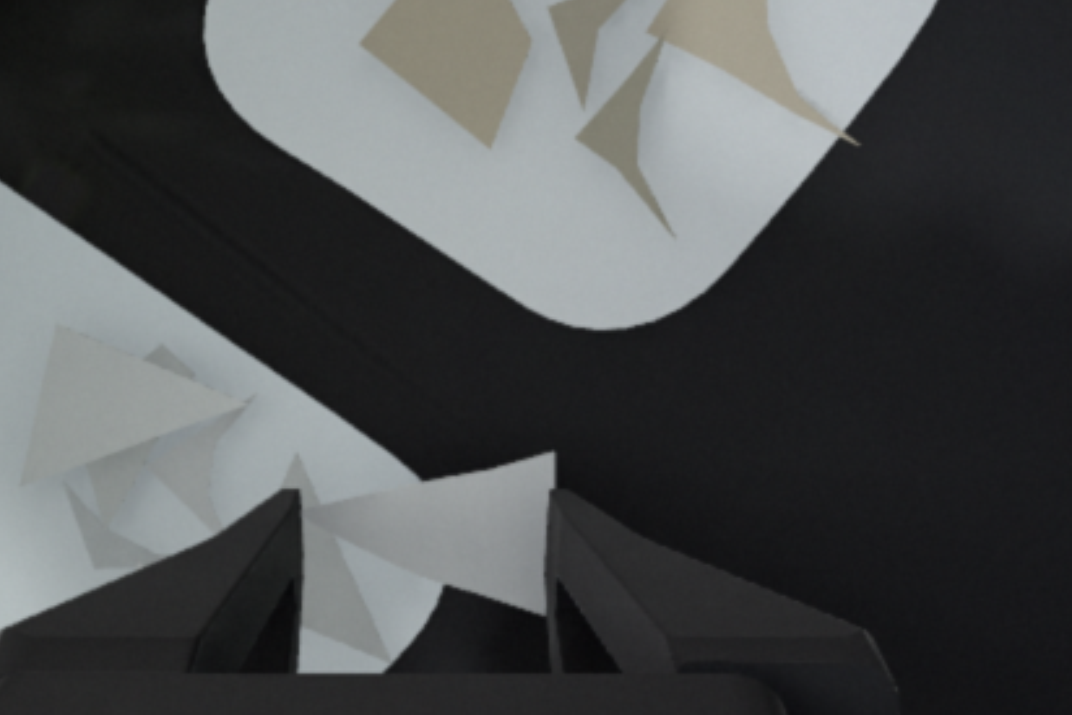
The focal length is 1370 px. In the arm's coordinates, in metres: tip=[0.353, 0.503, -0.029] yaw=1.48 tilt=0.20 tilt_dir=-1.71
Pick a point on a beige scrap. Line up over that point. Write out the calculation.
Beige scrap: pixel (472, 81)
Spot straight below the gripper: (459, 428)
Error right in the picture: about 0.001 m
Error up in the picture: about 0.058 m
Picture right, in the arm's axes = (cos(yaw), sin(yaw)) = (cos(1.48), sin(1.48)) = (0.091, 0.996)
Picture up, in the arm's axes = (-sin(yaw), cos(yaw)) = (-0.996, 0.091)
Move = error right * picture right + error up * picture up = 0.001 * (0.091, 0.996) + 0.058 * (-0.996, 0.091) = (-0.058, 0.006) m
Goal = tip + move = (0.353, 0.503) + (-0.058, 0.006) = (0.295, 0.509) m
Distance to move = sqrt((-0.058)^2 + 0.006^2) = 0.058 m
Already lined up (within 0.02 m)? 0.058 >= 0.02, so no
